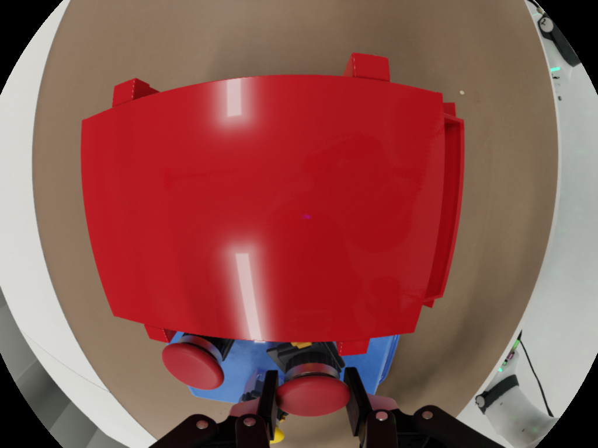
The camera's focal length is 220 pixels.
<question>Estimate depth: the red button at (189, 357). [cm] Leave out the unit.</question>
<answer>9.4</answer>
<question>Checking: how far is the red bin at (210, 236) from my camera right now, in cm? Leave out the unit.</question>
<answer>6.8</answer>
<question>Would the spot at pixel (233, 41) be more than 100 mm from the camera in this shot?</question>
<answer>yes</answer>
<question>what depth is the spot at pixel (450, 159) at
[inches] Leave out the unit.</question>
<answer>3.5</answer>
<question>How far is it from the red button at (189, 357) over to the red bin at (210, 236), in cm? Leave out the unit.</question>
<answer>7.8</answer>
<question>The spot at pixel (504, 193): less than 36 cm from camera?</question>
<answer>yes</answer>
